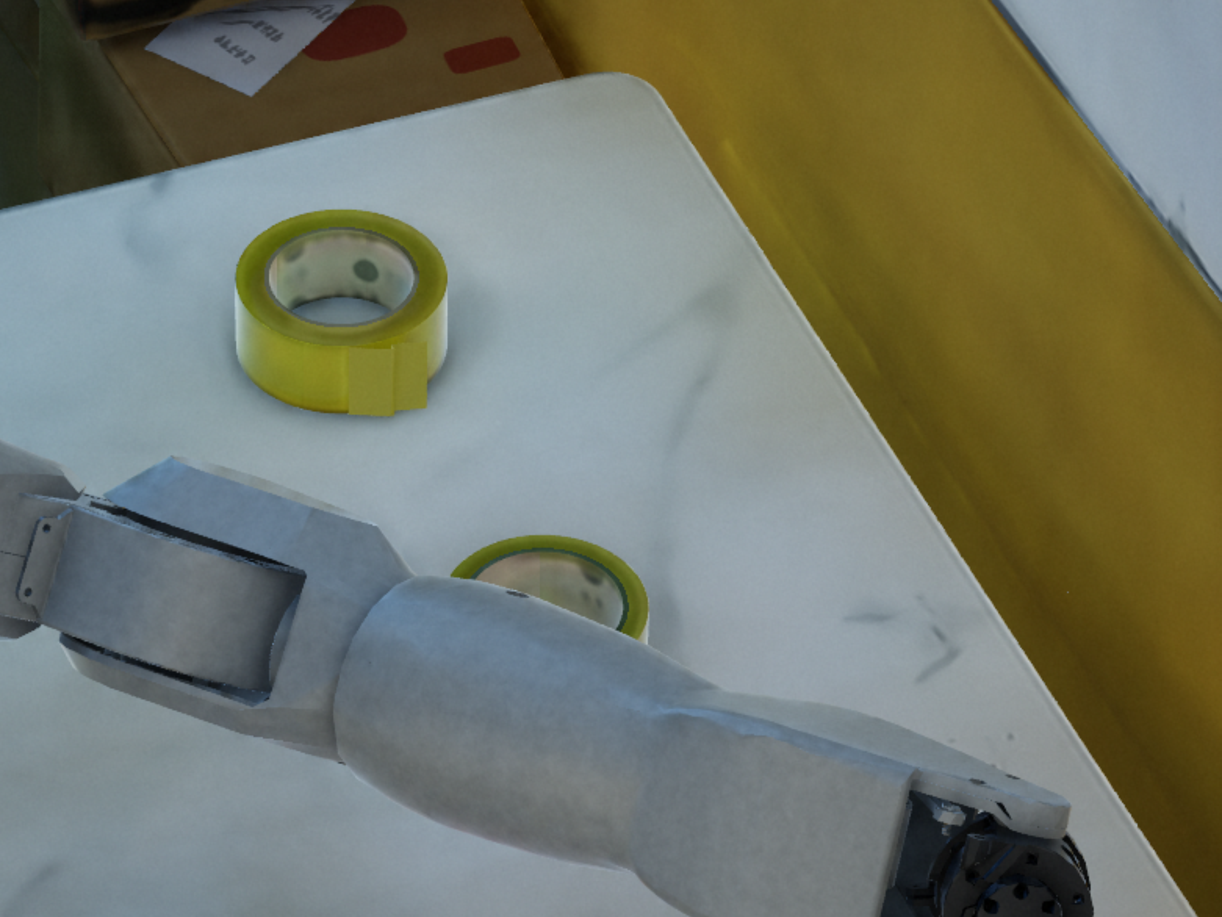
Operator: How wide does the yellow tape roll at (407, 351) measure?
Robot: Looks like 0.4 feet.
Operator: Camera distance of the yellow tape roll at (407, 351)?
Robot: 10.9 feet or so.
